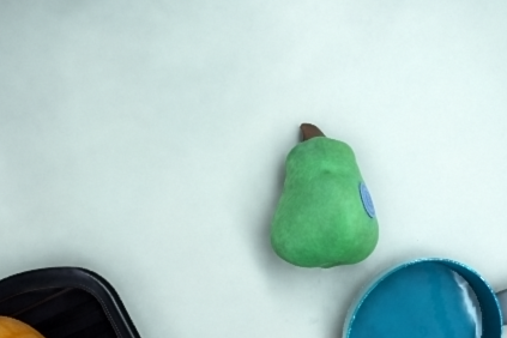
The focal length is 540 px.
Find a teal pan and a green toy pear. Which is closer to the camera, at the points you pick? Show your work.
Teal pan: pixel (445, 327), depth ≈ 34.7 cm
Green toy pear: pixel (336, 230), depth ≈ 29.8 cm
Compare the depths: 29.8 < 34.7
Closer: green toy pear
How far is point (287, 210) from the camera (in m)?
0.32
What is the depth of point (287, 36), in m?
0.37
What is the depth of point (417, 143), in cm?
36.3
